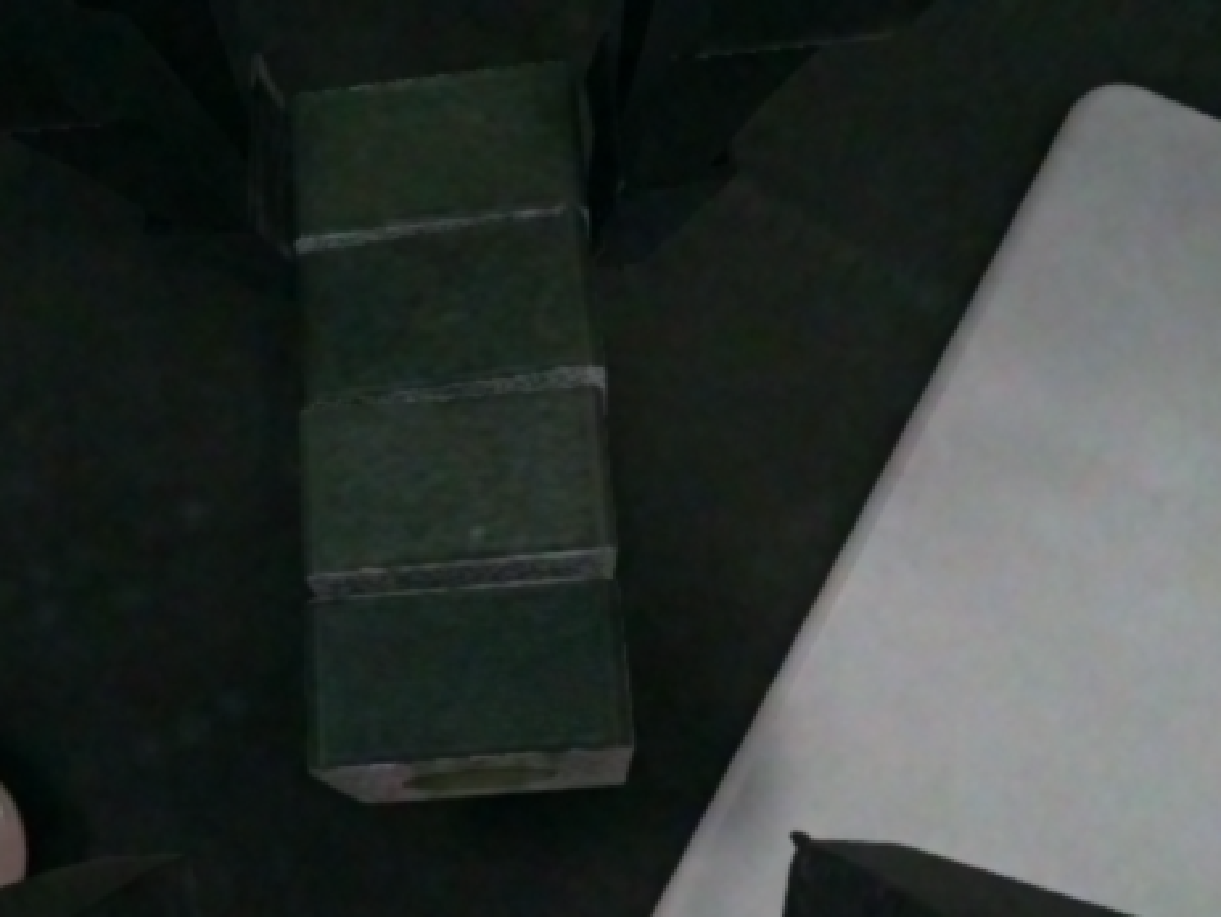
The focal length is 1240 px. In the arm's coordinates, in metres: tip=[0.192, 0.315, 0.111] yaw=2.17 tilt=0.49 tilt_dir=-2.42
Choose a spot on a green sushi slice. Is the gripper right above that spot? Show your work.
Green sushi slice: pixel (453, 157)
Where the gripper would land: (515, 900)
Offset right in the picture ~ -0.006 m
Offset up in the picture ~ 0.090 m
Picture right, in the arm's axes = (cos(yaw), sin(yaw)) = (cos(2.17), sin(2.17)) = (-0.564, 0.826)
Picture up, in the arm's axes = (-sin(yaw), cos(yaw)) = (-0.826, -0.564)
Move = offset right * picture right + offset up * picture up = -0.006 * (-0.564, 0.826) + 0.090 * (-0.826, -0.564) = (-0.071, -0.056) m
New position = tip + move = (0.192, 0.315) + (-0.071, -0.056) = (0.121, 0.259) m
Distance to move = sqrt((-0.071)**2 + (-0.056)**2) = 0.090 m
Lined up (within 0.02 m)? 0.090 >= 0.02, so no
